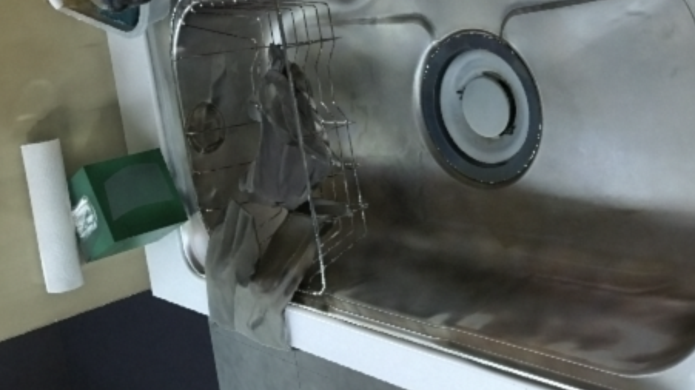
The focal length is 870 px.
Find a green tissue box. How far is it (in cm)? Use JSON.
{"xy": [142, 187], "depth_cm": 124.2}
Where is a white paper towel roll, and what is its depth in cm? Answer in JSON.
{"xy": [63, 268], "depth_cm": 124.3}
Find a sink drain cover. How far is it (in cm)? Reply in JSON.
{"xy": [469, 93], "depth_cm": 109.2}
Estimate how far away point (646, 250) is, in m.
0.910
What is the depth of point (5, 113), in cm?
125.3
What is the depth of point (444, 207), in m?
1.131
